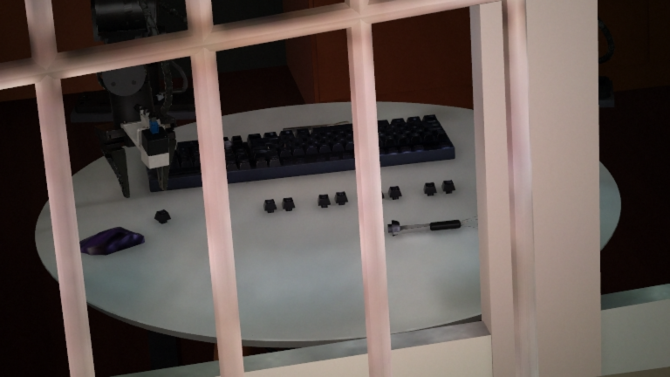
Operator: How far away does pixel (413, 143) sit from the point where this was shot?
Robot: I'd say 3.41 meters.
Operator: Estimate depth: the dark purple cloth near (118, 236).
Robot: Approximately 3.16 meters.
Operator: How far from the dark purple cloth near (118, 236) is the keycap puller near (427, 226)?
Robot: 0.41 meters or so.
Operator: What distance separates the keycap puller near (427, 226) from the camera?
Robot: Its depth is about 3.15 meters.
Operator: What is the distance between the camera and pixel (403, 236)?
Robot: 3.15 meters.
